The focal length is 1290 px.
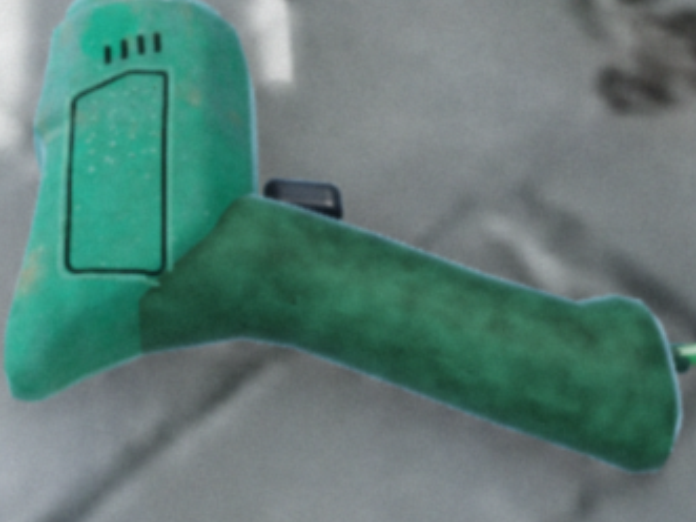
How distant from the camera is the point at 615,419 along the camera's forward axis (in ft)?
1.216

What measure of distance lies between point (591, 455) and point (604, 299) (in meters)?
0.048

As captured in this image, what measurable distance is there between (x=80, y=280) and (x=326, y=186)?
8.8 centimetres

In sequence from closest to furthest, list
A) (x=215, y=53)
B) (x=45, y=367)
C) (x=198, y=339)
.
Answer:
1. (x=45, y=367)
2. (x=198, y=339)
3. (x=215, y=53)

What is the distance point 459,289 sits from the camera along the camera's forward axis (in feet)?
1.271

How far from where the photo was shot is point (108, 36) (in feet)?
1.392

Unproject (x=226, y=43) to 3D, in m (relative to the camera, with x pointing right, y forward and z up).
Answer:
(-0.040, 0.434, 0.072)

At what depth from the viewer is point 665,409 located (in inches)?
14.57

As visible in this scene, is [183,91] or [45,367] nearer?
[45,367]

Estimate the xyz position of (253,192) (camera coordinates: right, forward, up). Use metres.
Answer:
(-0.029, 0.408, 0.021)

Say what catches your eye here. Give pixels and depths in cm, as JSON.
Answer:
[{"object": "green power drill", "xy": [148, 129], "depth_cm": 39.9}]

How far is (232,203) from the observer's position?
39.7 centimetres

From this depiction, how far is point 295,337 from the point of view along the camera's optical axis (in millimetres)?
395

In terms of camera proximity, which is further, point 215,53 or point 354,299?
point 215,53

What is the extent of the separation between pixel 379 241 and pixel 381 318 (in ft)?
0.092

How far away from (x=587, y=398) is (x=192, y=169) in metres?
0.136

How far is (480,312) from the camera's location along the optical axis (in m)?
0.383

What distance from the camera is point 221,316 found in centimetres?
38.9
